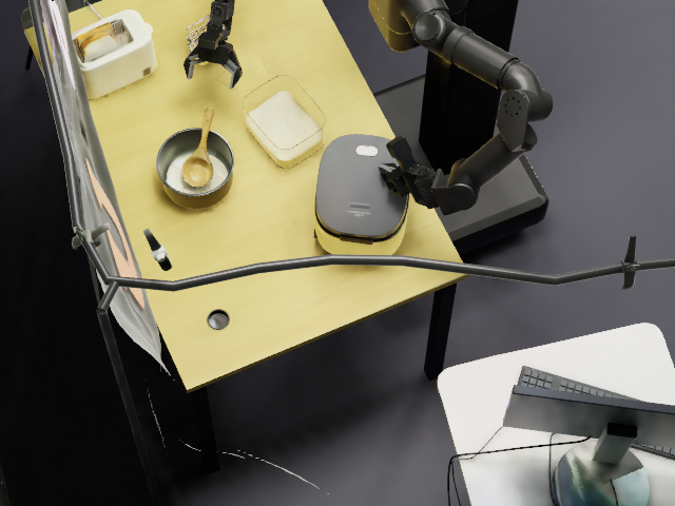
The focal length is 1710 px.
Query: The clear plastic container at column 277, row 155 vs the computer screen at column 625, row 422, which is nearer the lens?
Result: computer screen
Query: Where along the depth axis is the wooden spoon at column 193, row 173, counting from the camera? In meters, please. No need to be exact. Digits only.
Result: 4.6
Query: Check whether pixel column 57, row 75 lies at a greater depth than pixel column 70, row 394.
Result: no
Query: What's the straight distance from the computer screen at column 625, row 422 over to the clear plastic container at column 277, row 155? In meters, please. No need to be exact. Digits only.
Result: 1.2
